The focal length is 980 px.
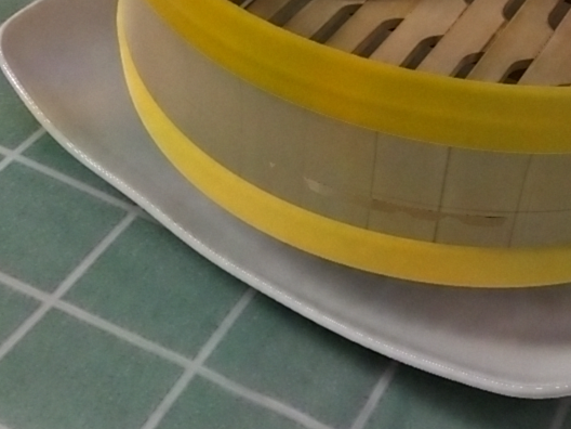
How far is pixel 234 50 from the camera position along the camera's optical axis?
9.16 inches

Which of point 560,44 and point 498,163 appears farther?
point 560,44

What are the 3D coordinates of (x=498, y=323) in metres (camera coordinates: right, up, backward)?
(0.060, -0.031, -0.275)

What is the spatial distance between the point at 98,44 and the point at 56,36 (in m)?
0.015

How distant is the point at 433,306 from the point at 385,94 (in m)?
0.084

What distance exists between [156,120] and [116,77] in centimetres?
6.7

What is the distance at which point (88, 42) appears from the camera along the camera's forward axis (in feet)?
1.145

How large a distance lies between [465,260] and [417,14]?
0.286 feet

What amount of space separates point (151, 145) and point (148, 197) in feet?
0.108

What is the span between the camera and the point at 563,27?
29.4 centimetres

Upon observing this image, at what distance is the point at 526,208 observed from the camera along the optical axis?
0.237 m

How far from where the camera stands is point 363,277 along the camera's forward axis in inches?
11.39

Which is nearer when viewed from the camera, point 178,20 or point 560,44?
point 178,20

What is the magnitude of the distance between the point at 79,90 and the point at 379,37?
10.9 centimetres

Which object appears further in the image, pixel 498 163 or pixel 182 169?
pixel 182 169

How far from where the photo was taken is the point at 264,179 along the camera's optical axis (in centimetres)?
25.8

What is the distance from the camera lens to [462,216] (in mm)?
241

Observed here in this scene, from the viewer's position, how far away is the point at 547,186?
9.15 inches

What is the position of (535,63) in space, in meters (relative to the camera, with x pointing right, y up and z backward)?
(0.073, 0.044, -0.281)

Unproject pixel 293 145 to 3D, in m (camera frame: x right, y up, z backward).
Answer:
(0.002, 0.017, -0.244)

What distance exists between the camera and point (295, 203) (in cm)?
25.6
